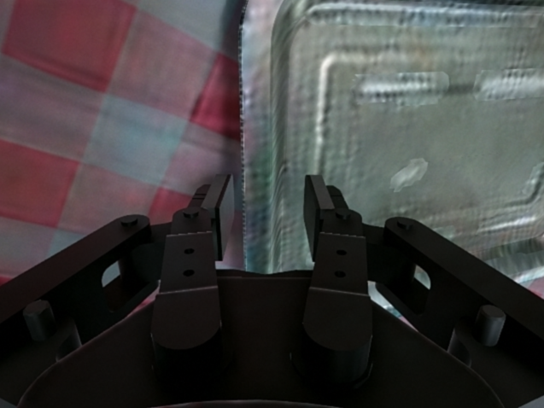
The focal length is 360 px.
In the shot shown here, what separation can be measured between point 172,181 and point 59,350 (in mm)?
89

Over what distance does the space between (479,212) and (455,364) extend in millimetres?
191

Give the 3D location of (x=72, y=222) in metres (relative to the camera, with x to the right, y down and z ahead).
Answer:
(-0.083, 0.008, 0.148)

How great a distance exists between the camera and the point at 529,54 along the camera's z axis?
0.186 m

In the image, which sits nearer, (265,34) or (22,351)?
(22,351)

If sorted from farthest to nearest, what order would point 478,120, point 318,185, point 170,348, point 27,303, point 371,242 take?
point 478,120
point 318,185
point 371,242
point 27,303
point 170,348

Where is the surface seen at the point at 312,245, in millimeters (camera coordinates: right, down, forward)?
(15, 15, 131)

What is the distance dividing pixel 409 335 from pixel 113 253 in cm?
7.7

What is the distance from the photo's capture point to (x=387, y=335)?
71 millimetres

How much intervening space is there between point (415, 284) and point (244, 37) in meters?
0.100

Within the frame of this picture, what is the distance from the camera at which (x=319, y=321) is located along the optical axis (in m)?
0.063

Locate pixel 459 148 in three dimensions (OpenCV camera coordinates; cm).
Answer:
(10.3, -3.1, 19.8)

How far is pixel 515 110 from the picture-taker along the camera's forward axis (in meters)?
0.200

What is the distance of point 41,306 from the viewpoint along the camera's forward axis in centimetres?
7.7

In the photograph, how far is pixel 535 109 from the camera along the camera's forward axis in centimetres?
20.5

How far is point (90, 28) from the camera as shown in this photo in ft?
0.401

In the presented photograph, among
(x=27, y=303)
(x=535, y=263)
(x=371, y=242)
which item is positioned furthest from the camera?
(x=535, y=263)

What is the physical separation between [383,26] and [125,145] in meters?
0.119

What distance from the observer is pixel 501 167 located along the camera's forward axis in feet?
0.711

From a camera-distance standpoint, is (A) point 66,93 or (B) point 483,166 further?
(B) point 483,166

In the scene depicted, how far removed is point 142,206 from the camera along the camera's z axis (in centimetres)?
15.5

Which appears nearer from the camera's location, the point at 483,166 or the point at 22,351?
the point at 22,351

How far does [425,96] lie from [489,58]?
0.038 meters
